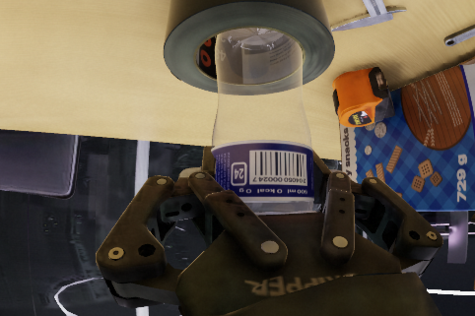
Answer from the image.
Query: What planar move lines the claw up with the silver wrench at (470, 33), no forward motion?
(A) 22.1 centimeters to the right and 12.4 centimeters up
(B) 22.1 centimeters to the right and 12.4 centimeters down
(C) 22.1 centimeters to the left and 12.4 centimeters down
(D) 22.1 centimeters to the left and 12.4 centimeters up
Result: A
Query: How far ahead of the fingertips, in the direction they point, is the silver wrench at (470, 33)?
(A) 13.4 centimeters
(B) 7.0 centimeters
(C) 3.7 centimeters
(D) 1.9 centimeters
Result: D
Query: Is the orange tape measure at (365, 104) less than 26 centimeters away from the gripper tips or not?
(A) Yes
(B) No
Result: A
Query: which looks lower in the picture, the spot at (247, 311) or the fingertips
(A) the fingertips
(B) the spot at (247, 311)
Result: B
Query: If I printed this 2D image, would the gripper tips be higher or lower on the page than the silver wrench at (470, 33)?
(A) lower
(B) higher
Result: A
